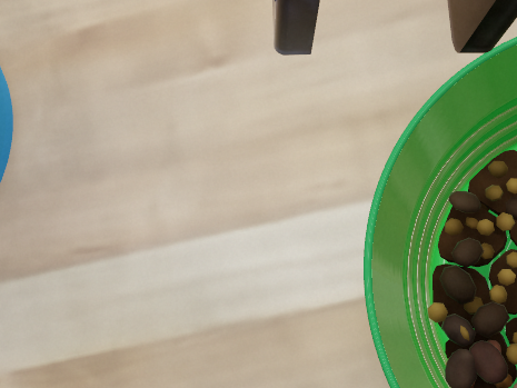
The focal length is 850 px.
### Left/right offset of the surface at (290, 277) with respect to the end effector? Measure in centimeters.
Looks like 1.2 cm left.

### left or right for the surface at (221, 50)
From what I can see, left.

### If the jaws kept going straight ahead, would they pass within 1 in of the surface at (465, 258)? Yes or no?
no

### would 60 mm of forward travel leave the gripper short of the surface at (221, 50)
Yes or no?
yes

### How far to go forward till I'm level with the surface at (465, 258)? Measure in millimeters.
Estimated 64 mm.

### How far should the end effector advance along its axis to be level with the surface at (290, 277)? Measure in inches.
3.7 in or so.

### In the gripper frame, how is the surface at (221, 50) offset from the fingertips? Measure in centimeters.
It's 3.2 cm left, 3.3 cm up and 9.7 cm forward in the gripper's frame.

